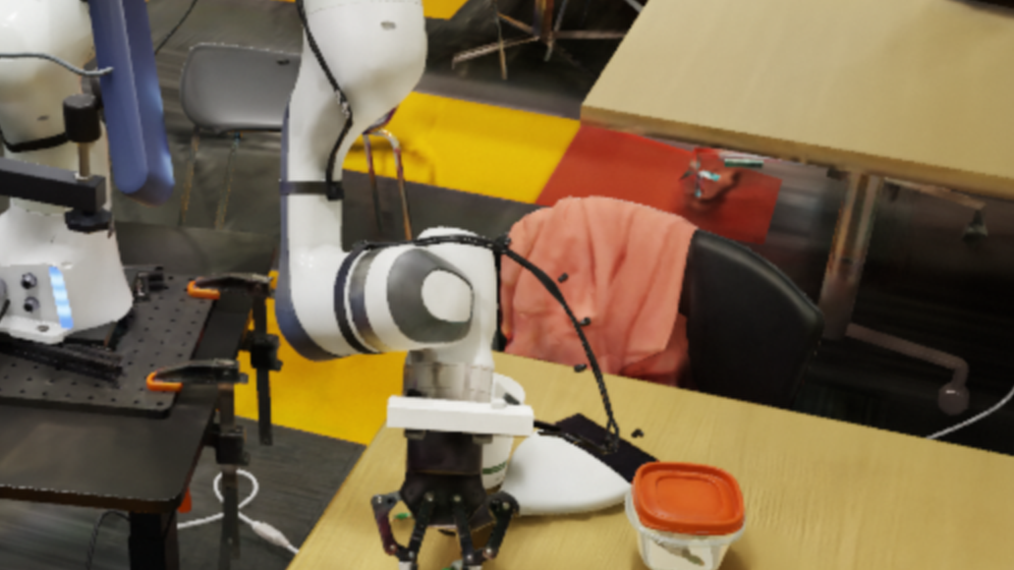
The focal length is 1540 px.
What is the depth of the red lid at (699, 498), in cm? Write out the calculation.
True span: about 11.5 cm
Edges: (633, 498), (742, 498)
Span in pixels = 742 - 633 = 109 px
Distance = focal length * true span / span in pixels = 1540 * 11.5 / 109 = 162.5 cm
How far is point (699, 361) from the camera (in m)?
2.160
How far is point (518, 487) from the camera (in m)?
1.671
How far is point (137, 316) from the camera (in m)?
1.843
